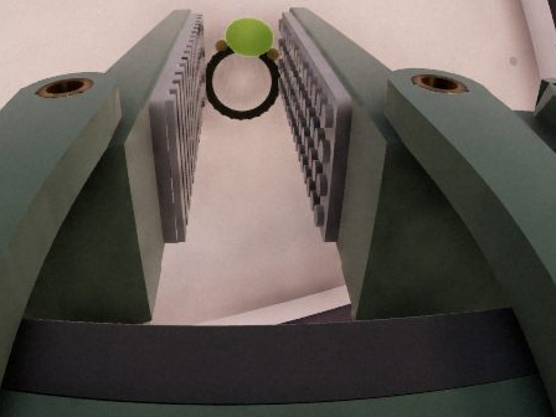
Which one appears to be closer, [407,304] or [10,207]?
[10,207]

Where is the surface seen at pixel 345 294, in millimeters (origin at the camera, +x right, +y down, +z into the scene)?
(22, 27, 148)

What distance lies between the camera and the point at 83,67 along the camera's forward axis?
134mm

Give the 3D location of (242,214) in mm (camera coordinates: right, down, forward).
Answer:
(-11, 2, 148)

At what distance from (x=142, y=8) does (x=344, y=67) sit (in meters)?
0.094

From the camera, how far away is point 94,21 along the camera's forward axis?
0.132m

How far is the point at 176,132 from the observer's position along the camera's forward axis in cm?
5.8

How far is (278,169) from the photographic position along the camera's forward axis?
0.146 m

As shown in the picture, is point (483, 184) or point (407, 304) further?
point (407, 304)

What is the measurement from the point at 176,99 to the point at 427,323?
0.150 feet

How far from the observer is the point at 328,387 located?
2.2cm

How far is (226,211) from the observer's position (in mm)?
147

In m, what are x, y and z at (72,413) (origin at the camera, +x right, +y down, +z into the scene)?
(-0.009, 0.010, 0.019)

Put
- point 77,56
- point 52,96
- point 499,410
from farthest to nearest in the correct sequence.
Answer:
1. point 77,56
2. point 52,96
3. point 499,410

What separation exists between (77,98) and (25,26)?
0.120 meters

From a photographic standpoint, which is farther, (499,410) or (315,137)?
(315,137)

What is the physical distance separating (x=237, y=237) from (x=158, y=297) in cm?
3.3

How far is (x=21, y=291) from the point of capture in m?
0.023

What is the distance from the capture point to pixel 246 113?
0.122 meters

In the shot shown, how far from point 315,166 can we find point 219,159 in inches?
3.17

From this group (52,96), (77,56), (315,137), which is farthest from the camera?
(77,56)

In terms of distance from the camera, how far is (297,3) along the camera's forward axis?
0.137 metres

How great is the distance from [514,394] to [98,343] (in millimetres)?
21
